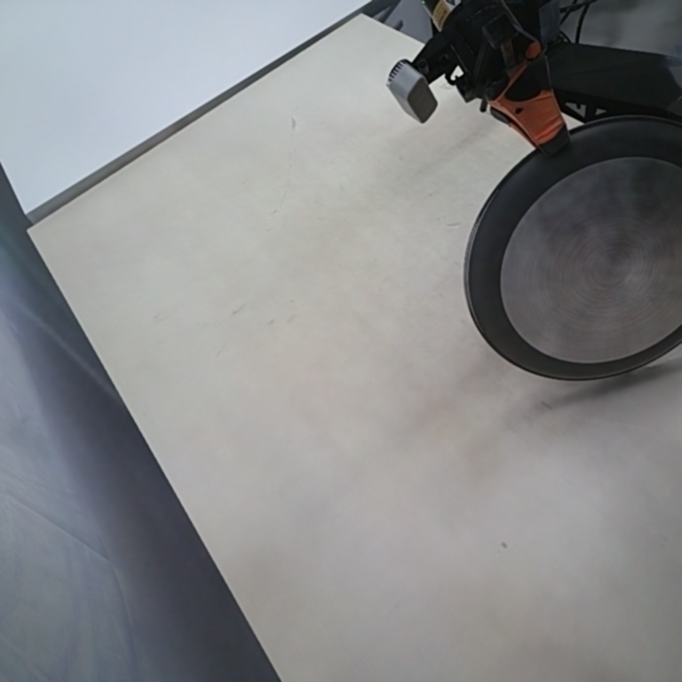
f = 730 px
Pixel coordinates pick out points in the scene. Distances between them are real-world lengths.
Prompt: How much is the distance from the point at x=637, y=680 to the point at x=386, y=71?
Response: 93.4 cm

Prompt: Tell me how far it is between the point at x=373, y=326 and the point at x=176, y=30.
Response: 91.2 cm

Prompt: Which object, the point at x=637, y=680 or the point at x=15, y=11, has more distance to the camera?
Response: the point at x=15, y=11

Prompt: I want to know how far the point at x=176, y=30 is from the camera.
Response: 144.9 cm

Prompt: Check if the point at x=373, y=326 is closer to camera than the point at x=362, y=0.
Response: yes

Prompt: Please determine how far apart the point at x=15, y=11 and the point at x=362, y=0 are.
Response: 95.1 cm

